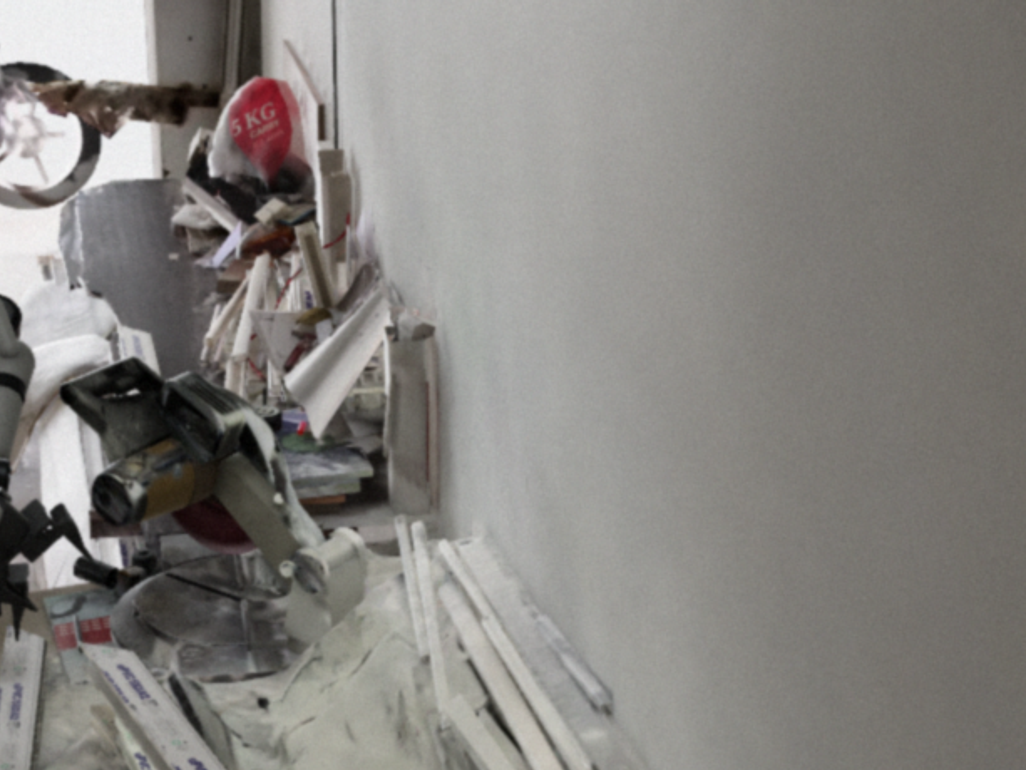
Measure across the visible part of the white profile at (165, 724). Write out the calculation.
Actual span ~ 6.9 cm
Endpoints: (139, 745), (182, 711)
Span in the image = sqrt((182 - 139)**2 + (745 - 711)**2) = 55 px
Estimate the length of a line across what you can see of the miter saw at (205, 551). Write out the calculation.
Actual span ~ 49.0 cm
Endpoints: (65, 382), (289, 651)
Span in the image = sqrt((289 - 65)**2 + (651 - 382)**2) = 350 px
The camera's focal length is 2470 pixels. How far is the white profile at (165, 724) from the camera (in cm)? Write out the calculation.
Distance = focal length * actual span / span in the image = 2470 * 6.9 / 55 = 309.9 cm
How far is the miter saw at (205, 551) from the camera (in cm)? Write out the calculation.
Distance = focal length * actual span / span in the image = 2470 * 49.0 / 350 = 345.8 cm
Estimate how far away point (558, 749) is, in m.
2.809
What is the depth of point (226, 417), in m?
3.416
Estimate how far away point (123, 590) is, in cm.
373.6
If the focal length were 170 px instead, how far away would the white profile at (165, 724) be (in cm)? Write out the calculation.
Distance = focal length * actual span / span in the image = 170 * 6.9 / 55 = 21.3 cm
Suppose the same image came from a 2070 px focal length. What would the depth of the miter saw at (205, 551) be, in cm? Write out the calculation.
Distance = focal length * actual span / span in the image = 2070 * 49.0 / 350 = 289.8 cm
